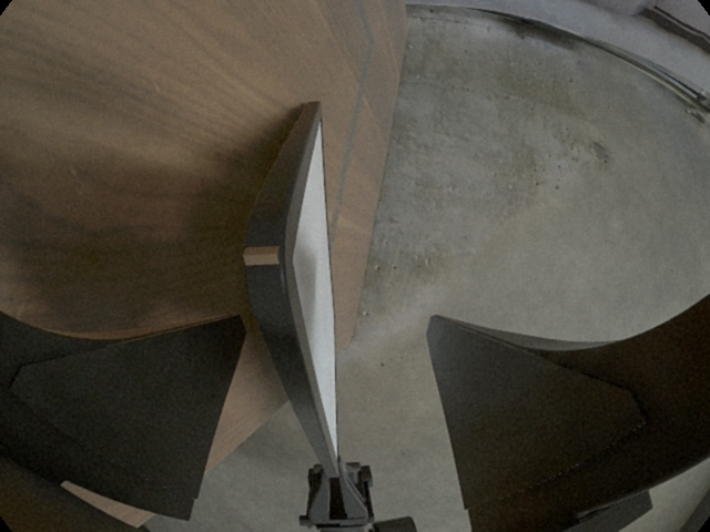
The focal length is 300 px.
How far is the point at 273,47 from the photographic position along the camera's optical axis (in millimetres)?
160

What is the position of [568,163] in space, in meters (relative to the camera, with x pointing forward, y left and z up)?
(0.485, -0.443, 0.213)

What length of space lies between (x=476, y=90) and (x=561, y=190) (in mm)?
274

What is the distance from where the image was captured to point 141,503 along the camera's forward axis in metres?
0.041

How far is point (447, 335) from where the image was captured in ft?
0.291

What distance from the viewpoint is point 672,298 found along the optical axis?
1.381 ft

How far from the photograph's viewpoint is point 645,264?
44.4 centimetres

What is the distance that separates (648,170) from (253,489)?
1339mm

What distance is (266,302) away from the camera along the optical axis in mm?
71

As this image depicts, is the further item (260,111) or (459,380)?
(260,111)

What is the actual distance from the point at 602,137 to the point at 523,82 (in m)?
0.220

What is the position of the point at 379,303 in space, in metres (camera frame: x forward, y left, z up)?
(0.580, -0.049, -0.073)

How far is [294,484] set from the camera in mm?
639

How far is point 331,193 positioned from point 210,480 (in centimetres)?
96.6

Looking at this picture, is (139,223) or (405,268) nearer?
(139,223)

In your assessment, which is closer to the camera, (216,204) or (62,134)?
(62,134)

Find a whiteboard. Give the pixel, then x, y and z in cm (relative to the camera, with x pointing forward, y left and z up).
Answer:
[284,267], at (7.0, 1.7, 0.0)

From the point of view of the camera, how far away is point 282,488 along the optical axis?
648mm
